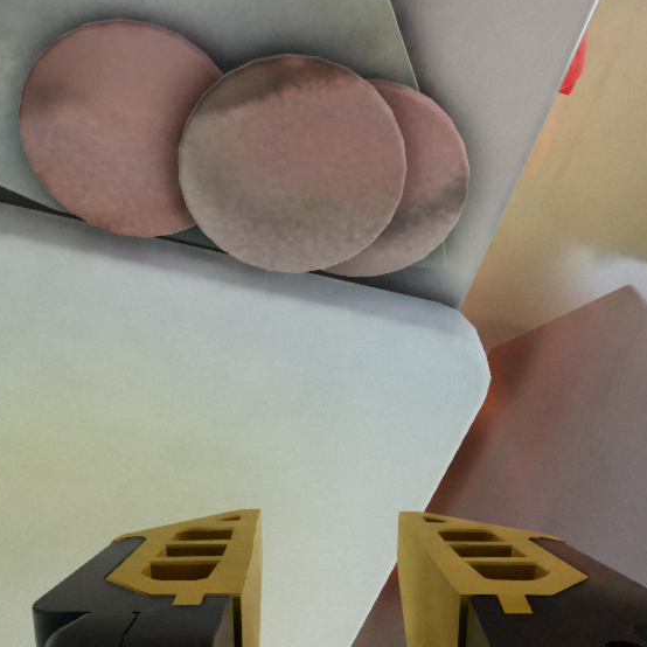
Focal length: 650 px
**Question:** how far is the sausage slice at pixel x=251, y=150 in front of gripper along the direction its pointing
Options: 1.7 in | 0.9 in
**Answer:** 1.7 in

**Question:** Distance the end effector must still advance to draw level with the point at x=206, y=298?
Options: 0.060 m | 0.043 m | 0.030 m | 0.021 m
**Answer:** 0.060 m

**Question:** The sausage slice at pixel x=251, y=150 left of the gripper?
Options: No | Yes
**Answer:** Yes

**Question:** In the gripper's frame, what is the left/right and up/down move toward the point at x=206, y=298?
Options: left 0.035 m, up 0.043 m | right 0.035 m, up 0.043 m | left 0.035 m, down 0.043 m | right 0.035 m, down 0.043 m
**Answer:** left 0.035 m, up 0.043 m

